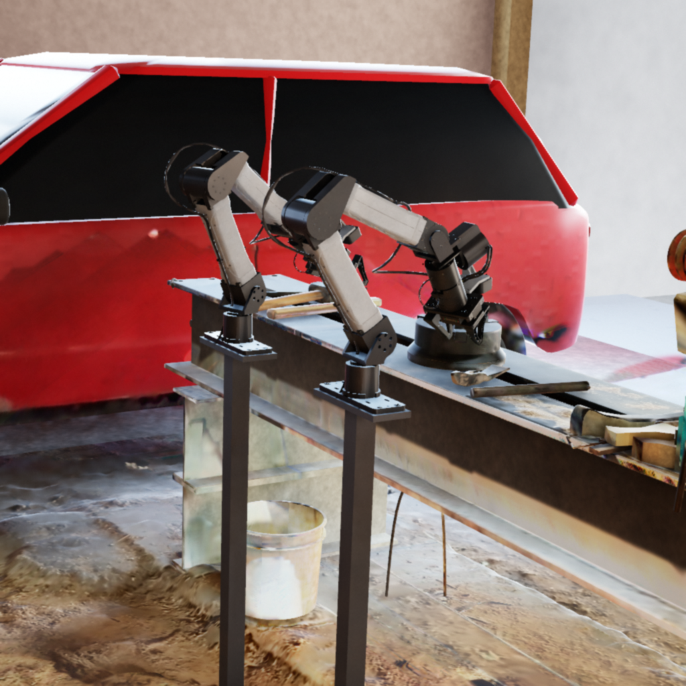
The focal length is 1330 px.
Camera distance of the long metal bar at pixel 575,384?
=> The camera is 2.57 m from the long metal bar at pixel 575,384.
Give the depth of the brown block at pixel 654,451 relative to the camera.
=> It's about 2.12 m away.
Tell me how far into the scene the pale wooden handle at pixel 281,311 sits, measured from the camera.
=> I'd say 3.16 m.
